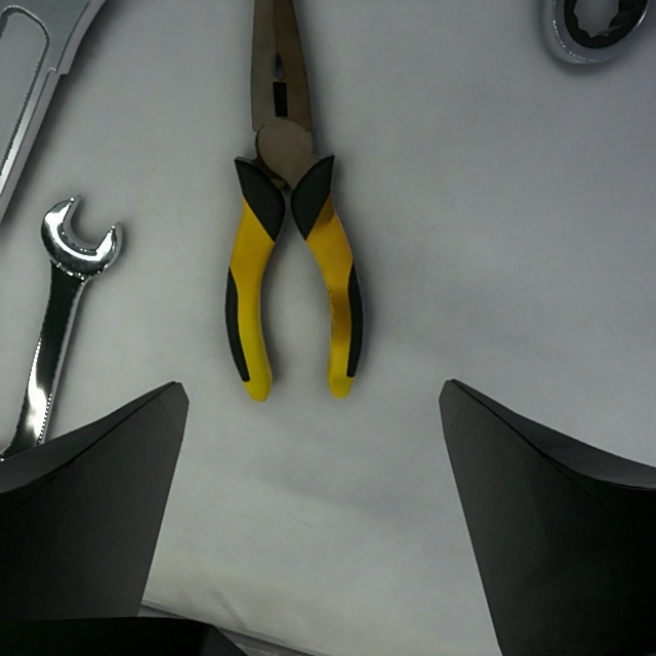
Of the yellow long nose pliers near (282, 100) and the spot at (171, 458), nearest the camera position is the spot at (171, 458).
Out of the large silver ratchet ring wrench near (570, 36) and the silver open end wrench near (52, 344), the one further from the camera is the silver open end wrench.
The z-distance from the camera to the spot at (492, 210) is 7.7 inches.
